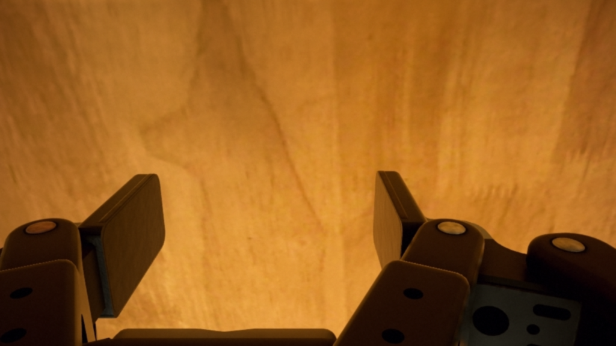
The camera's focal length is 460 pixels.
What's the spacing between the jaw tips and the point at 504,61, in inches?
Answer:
approximately 3.4 inches
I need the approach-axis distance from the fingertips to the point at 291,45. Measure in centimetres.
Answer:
approximately 2.4 centimetres
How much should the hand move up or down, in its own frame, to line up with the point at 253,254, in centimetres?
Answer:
4.4 centimetres down
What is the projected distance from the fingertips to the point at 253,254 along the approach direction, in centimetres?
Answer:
approximately 4.6 centimetres
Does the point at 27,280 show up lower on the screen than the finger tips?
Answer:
yes
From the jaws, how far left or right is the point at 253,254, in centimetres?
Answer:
1.2 centimetres left
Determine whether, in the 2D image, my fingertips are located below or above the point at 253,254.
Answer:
above
